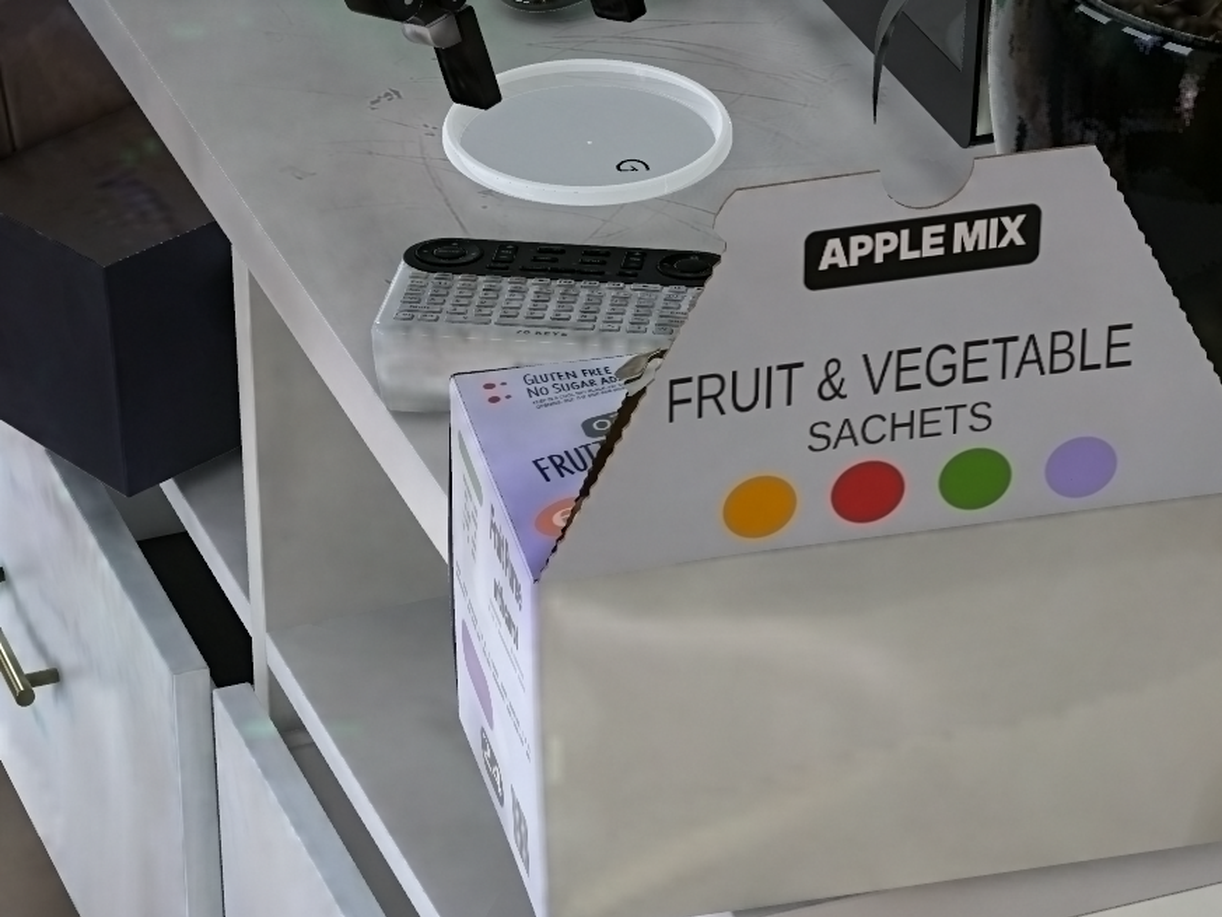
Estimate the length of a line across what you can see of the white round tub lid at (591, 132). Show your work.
Physical size ≈ 11.8 cm
Endpoints: (442, 132), (732, 132)
Size in pixels = 732 - 442 = 290 px
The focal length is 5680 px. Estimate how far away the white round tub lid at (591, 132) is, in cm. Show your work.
Depth = focal length * physical size / size in pixels = 5680 * 11.8 / 290 = 231.1 cm
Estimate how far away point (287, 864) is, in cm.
233.5
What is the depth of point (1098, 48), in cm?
192.0
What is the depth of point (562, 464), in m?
1.840
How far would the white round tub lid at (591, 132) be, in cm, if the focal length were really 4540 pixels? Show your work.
Depth = focal length * physical size / size in pixels = 4540 * 11.8 / 290 = 184.7 cm
